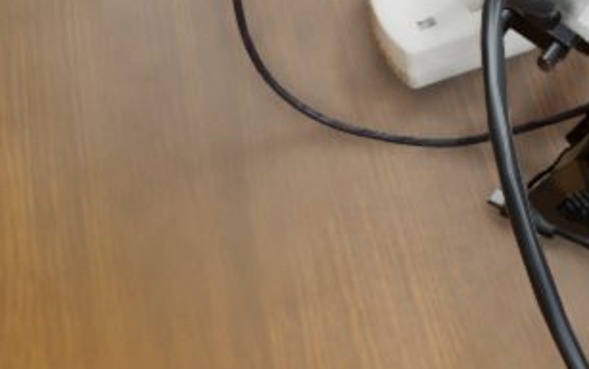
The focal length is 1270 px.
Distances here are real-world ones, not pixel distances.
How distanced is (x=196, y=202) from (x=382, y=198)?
0.078m

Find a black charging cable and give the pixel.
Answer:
[440,145]

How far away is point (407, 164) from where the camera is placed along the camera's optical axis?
1.724 ft

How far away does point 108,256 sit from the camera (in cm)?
52.2

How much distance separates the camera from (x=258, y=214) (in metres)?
0.523

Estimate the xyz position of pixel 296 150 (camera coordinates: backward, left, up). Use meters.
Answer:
(-0.537, -0.001, 0.014)

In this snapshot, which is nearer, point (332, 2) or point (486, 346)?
point (486, 346)

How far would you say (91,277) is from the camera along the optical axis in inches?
20.39

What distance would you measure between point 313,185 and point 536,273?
0.253 m

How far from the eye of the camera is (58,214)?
538 mm

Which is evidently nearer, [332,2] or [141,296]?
[141,296]

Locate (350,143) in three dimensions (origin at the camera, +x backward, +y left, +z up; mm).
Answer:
(-535, -23, 17)

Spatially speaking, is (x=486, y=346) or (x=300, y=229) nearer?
(x=486, y=346)

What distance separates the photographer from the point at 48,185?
1.793ft

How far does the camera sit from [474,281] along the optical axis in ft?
1.611

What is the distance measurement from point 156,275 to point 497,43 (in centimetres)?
24.0

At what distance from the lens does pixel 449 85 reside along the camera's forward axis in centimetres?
54.4

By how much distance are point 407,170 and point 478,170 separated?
0.029 m
